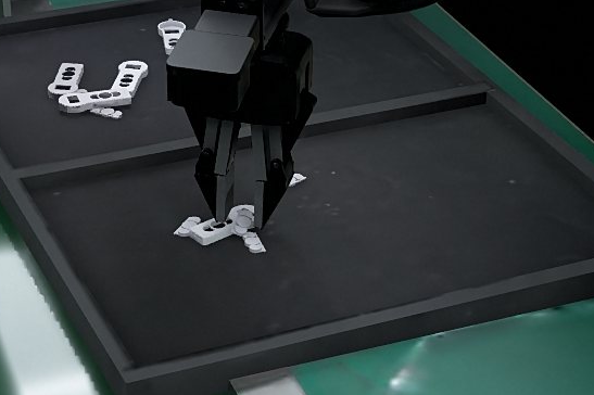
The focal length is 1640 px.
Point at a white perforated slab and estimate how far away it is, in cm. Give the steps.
Pixel: (97, 99)
Endpoints: (58, 104), (131, 97)
Size in pixels = √((131 - 58)² + (104 - 97)²) = 73 px
Physical size ≈ 5.9 cm
Depth = focal length · physical size / size in pixels = 1640 · 5.9 / 73 = 132.5 cm
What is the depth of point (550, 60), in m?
1.56
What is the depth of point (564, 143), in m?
1.29
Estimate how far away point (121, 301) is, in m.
1.10
